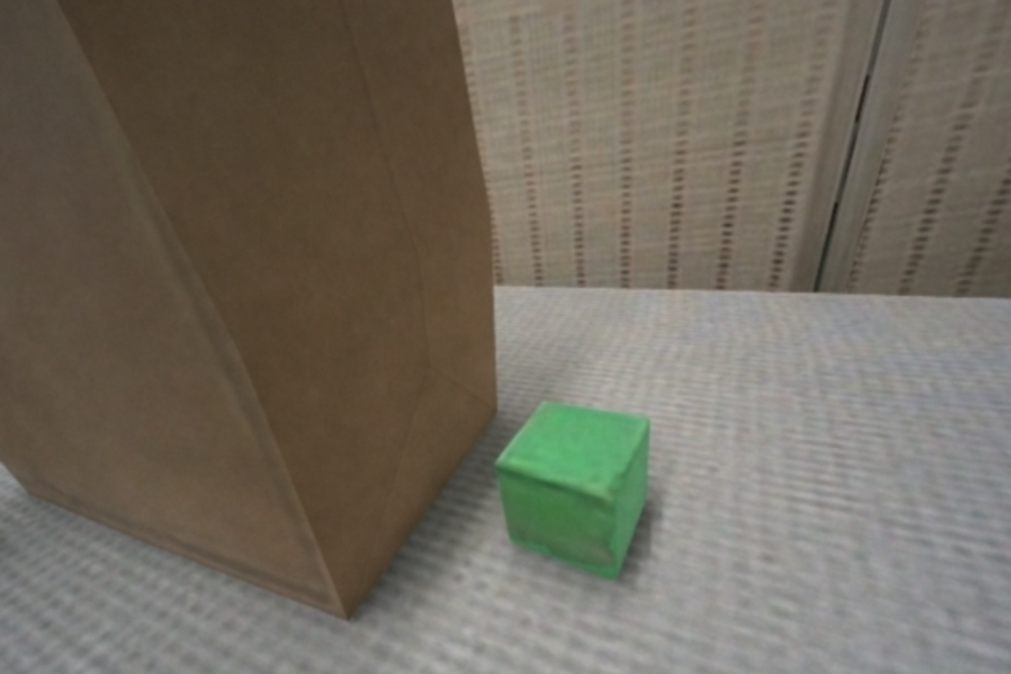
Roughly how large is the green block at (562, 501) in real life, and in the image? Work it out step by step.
Physical size ≈ 7.2 cm
Opposite edges: (543, 554), (597, 409)
Apparent size = √((597 - 543)² + (554 - 409)²) = 155 px
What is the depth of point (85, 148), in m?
0.106
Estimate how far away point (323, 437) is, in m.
0.151
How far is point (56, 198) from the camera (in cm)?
12.1
